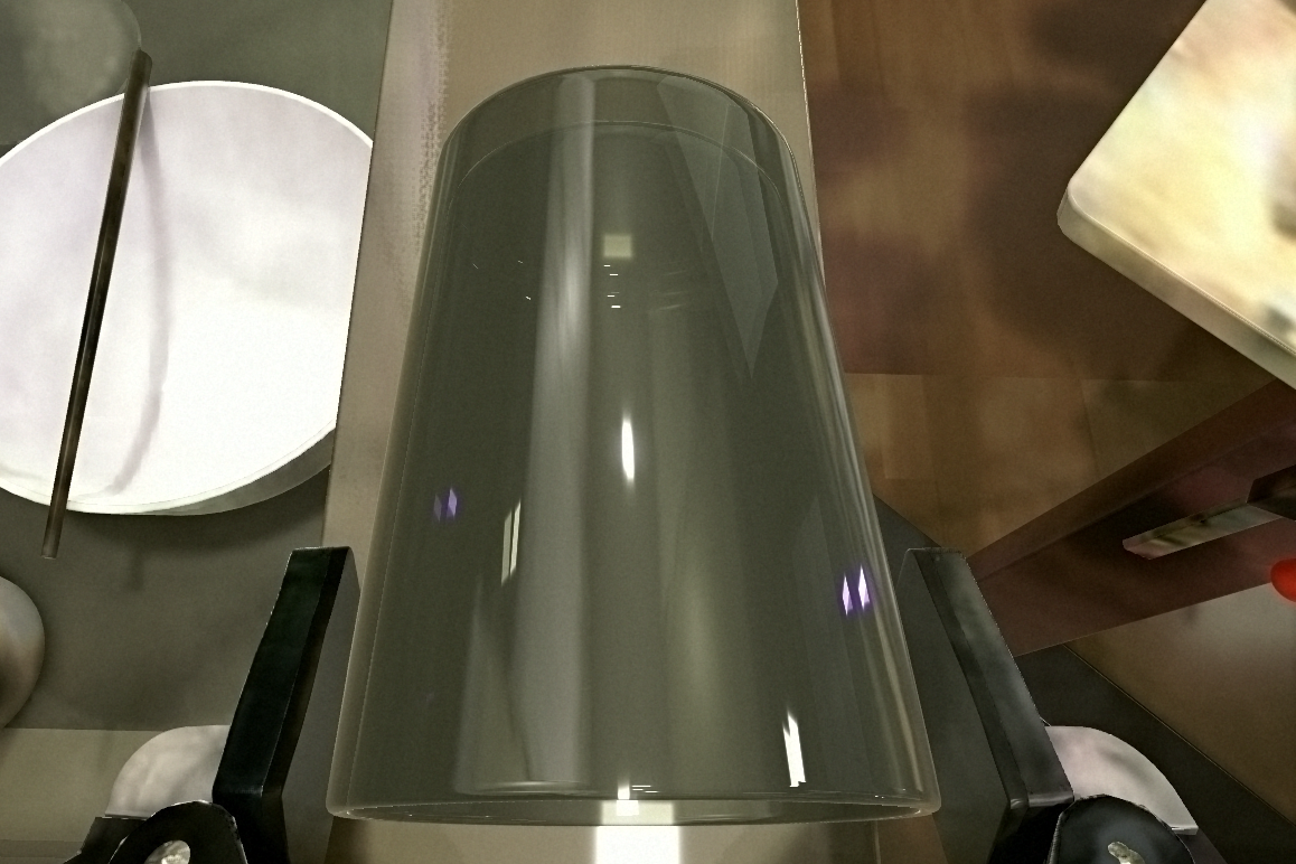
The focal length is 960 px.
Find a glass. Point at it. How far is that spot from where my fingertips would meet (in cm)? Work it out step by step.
Where the fingertips would meet: pixel (625, 555), depth ~ 13.8 cm
Glass: pixel (677, 467), depth ~ 10.9 cm
Ahead = object depth - fingertip depth = 10.9 - 13.8 = -2.9 cm
Right of the fingertips ~ 0.5 cm
Down from the fingertips ~ -1.6 cm
Straight-line distance = sqrt(ahead**2 + right**2 + down**2) = sqrt((-2.9)**2 + 0.5**2 + (-1.6)**2) = 3.3 cm
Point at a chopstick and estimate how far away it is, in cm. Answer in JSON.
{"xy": [114, 198], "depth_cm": 33.4}
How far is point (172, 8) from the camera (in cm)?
50.6
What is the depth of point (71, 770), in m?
0.354
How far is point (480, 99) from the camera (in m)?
0.212
